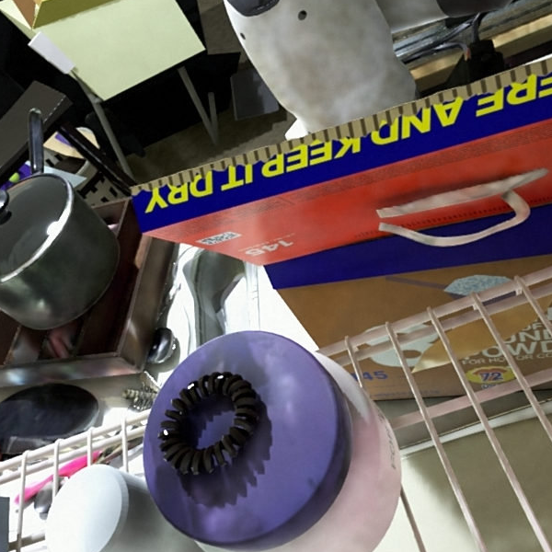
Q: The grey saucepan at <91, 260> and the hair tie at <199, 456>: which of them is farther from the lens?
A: The grey saucepan.
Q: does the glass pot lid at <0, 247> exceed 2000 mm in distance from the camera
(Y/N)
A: N.
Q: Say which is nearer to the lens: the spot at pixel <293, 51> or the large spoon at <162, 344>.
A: The spot at pixel <293, 51>.
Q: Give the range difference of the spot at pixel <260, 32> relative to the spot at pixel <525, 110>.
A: Roughly 101 mm.
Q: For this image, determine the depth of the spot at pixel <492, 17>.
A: Roughly 1023 mm.
